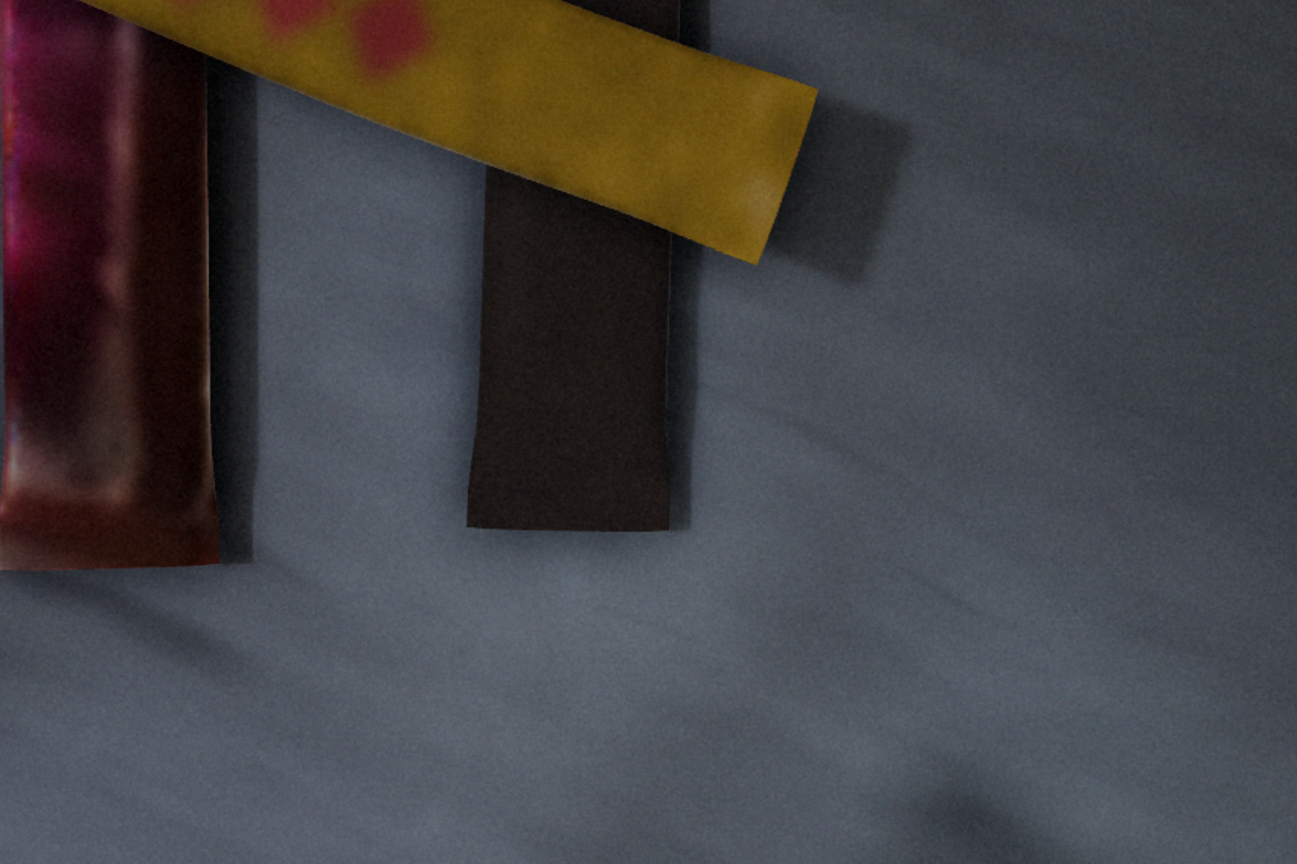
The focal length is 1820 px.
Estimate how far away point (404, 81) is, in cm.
17.7
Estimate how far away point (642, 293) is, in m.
0.196
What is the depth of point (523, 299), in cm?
19.5
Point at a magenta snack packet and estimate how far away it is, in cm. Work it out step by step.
Pixel: (101, 86)
Endpoints: (3, 268), (208, 268)
Apparent span = 208 - 3 = 205 px
Actual span ≈ 2.1 cm
Distance from the camera = focal length × actual span / apparent span = 1820 × 2.1 / 205 = 18.6 cm
